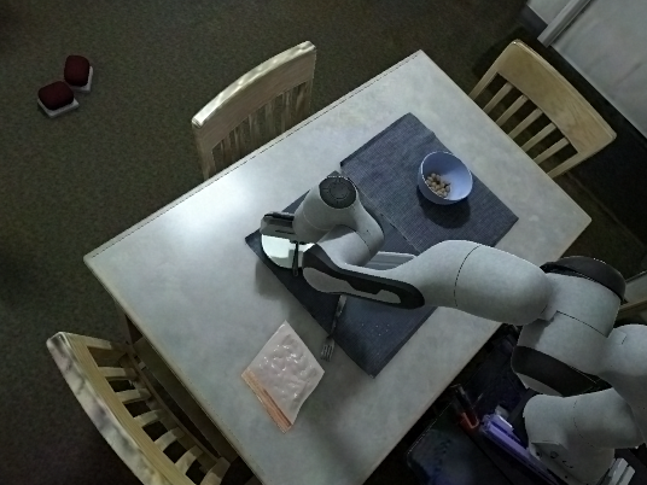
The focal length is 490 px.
- Of the two, the maroon rounded block at (x=59, y=103) and the chair at (x=95, y=383), which is closest to the camera?
- The chair
- Depth of the surface at (x=274, y=176) from the viewer?
- 127 cm
- The surface at (x=187, y=7) is how far from the camera?
- 240 cm
- quick q: the surface at (x=336, y=245) under 210 cm from the cam? Reply YES or NO.
- YES
- Report the depth value at the surface at (x=204, y=151).
- 118 cm
- Compute the depth of the surface at (x=299, y=150) in camera coordinates.
- 133 cm
